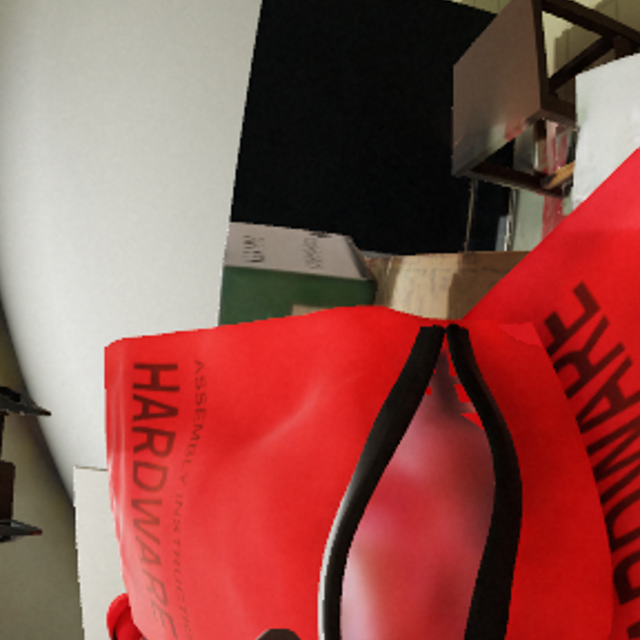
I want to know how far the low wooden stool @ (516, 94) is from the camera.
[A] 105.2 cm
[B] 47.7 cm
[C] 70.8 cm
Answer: [A]
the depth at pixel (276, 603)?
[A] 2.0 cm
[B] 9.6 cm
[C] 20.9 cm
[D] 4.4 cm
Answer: [B]
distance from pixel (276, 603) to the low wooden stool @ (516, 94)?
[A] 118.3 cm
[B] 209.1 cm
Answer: [A]
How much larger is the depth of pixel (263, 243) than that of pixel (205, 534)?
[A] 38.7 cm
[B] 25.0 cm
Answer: [A]
